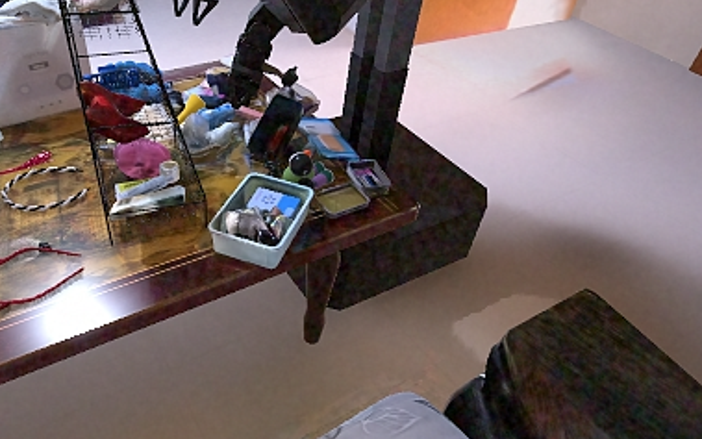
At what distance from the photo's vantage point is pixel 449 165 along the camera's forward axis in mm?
1700

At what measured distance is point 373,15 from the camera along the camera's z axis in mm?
1328

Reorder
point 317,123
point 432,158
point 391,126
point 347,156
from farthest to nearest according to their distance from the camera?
point 432,158 > point 391,126 > point 317,123 > point 347,156

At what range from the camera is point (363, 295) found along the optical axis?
1.473 meters

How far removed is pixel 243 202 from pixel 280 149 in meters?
0.180

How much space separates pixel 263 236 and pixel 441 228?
28.73 inches

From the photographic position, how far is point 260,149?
113.6 cm

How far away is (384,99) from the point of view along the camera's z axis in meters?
1.387

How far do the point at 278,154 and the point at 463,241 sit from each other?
0.724 meters

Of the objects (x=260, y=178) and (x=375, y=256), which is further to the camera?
(x=375, y=256)

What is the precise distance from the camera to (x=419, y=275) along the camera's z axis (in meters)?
1.589

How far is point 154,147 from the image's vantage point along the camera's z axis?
1.016 meters

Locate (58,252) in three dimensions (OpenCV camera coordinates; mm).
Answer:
(-508, 58, 853)

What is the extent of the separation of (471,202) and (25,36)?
1.205 m

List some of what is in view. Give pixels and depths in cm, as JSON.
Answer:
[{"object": "pale green basket", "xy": [282, 186], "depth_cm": 102.5}]

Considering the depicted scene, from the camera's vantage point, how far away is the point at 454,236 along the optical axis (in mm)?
1565

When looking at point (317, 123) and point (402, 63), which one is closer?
point (317, 123)

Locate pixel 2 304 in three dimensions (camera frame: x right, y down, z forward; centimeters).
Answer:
(-54.6, 13.4, 75.8)
